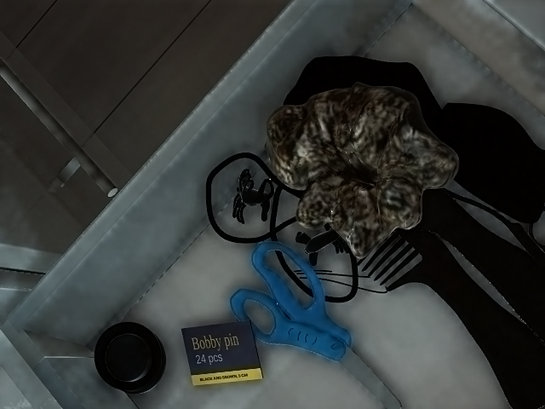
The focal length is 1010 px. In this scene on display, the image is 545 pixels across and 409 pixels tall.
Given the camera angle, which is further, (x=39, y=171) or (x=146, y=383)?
(x=39, y=171)

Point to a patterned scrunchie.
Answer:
(376, 179)

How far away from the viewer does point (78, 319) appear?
678 mm

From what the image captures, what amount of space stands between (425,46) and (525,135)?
9.0 cm

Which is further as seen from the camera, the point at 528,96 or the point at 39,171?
the point at 39,171

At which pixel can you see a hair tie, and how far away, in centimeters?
(278, 183), 65.9 centimeters

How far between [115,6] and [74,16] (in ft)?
0.224

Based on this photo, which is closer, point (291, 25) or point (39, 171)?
point (291, 25)

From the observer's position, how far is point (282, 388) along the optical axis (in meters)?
0.654

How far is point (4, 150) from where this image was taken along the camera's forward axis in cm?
78.1

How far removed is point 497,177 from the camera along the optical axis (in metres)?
0.619

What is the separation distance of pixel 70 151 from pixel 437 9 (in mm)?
369

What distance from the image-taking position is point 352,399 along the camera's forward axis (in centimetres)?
63.8

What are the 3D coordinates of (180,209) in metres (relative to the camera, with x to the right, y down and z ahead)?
(-0.060, 0.003, 0.666)

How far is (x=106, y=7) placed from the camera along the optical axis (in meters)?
1.478

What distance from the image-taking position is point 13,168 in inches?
29.97

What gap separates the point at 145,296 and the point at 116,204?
0.285 ft

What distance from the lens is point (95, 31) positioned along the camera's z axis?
147.9 cm

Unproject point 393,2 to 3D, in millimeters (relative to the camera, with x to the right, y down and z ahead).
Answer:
(79, -131, 657)
